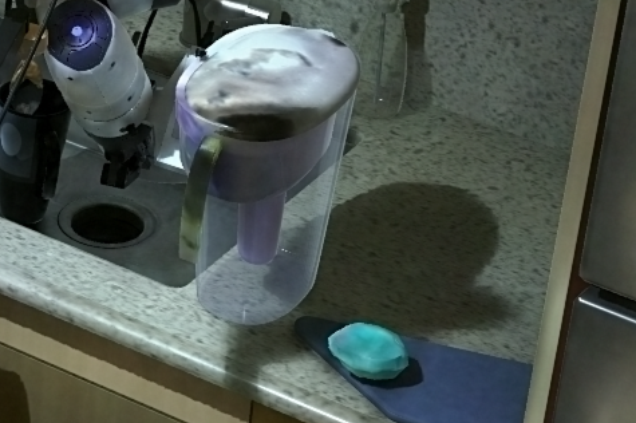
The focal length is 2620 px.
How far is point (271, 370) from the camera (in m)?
2.580
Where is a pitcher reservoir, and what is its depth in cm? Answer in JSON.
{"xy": [252, 176], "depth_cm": 249.6}
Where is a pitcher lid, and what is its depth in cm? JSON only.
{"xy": [261, 82], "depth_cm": 251.7}
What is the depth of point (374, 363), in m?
2.527
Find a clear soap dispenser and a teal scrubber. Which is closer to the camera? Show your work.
Clear soap dispenser: at (378, 54), depth ~ 296.1 cm
Teal scrubber: at (375, 346), depth ~ 253.0 cm
Comparison: 253.0 < 296.1
Answer: teal scrubber
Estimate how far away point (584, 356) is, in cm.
217.8
